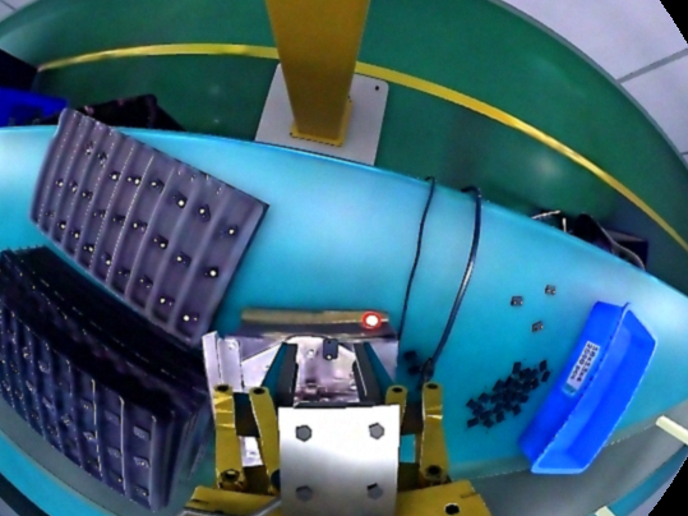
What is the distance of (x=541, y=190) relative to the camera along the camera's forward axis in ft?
3.67

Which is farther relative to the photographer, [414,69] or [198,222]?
[414,69]

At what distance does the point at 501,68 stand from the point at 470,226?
1274 millimetres

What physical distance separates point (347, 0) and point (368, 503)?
0.48m

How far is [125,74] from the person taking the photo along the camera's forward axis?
0.90 m

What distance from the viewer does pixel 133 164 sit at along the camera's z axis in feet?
0.89

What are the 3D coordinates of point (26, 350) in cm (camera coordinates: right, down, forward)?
(-35.1, 11.0, 17.0)

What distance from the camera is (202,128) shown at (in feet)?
3.18

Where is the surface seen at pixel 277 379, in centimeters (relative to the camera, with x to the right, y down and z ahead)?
(-3.5, 6.7, 14.7)

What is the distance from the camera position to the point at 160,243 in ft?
0.94

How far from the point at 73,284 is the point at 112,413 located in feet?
0.62

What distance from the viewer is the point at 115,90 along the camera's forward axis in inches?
35.36

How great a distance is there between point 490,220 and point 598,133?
1.67 meters

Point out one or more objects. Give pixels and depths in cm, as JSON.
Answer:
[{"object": "stacked tray", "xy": [88, 299], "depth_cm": 25.9}, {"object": "blue parts bin", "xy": [600, 353], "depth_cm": 30.9}, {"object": "slotted component tray", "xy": [193, 293], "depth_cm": 29.5}]

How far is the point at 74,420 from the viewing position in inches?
7.11

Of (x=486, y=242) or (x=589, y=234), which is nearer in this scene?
(x=486, y=242)

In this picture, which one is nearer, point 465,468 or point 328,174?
point 328,174

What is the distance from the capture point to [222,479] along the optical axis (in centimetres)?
6.8
